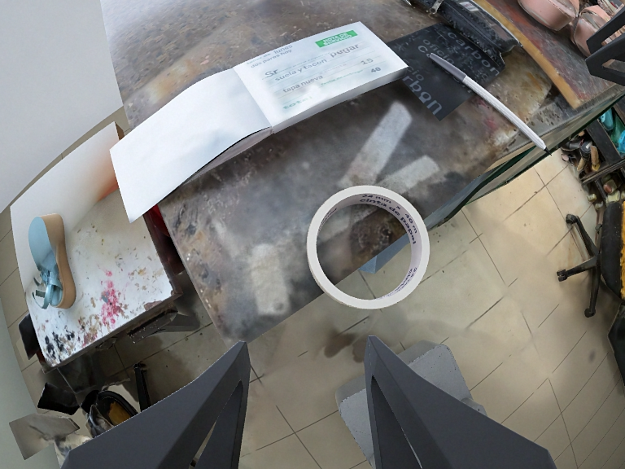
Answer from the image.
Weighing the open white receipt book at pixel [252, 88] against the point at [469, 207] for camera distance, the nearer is the open white receipt book at pixel [252, 88].
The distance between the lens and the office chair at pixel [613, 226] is 100.7 centimetres.
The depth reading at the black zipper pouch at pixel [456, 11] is 28.9 centimetres.
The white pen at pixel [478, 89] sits 27.9 centimetres from the camera.
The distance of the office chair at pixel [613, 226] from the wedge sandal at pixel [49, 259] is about 224.3 centimetres.
